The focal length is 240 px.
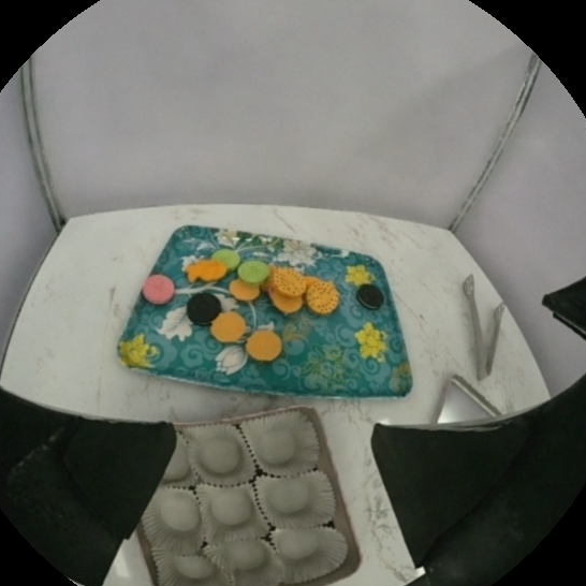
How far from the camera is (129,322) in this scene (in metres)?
0.25

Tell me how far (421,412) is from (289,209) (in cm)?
46.2

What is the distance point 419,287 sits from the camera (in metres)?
0.45

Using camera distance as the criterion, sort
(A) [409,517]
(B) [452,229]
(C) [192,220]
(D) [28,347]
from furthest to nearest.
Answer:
(B) [452,229]
(C) [192,220]
(D) [28,347]
(A) [409,517]

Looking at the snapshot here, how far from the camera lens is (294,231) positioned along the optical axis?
466mm

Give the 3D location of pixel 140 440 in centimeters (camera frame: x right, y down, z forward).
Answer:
(-5.0, 4.9, 5.8)

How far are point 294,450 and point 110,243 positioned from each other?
0.44 metres

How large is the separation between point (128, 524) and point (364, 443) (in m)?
0.26

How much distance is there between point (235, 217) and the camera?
45.8 cm

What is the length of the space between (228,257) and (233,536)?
359 mm

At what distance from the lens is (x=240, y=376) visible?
259mm

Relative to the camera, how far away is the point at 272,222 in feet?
1.54

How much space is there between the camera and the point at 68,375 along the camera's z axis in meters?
0.20

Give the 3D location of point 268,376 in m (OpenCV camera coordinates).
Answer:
(-0.027, 0.096, 0.267)

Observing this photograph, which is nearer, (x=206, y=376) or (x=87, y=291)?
(x=206, y=376)

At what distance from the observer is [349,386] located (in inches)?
10.96

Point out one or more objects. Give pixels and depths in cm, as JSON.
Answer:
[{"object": "orange cookie", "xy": [269, 350], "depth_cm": 27.7}, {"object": "white paper cup", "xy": [318, 503], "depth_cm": 17.6}]

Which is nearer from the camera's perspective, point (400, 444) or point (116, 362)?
point (400, 444)
